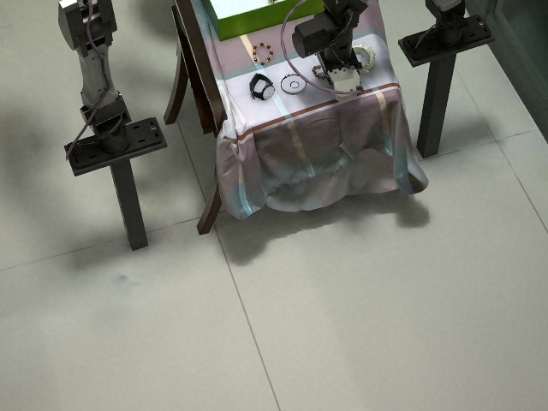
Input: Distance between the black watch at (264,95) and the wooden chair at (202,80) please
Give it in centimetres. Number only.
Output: 23
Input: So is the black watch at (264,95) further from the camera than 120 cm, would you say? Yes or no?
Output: Yes
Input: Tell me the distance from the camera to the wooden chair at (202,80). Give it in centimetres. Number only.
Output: 215
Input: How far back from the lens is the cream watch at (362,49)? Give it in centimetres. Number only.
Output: 239
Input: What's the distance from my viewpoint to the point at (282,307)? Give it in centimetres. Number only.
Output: 254
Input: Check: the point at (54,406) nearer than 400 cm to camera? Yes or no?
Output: Yes
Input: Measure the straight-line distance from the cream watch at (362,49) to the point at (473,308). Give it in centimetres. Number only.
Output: 68
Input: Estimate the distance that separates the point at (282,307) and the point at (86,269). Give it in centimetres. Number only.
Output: 49
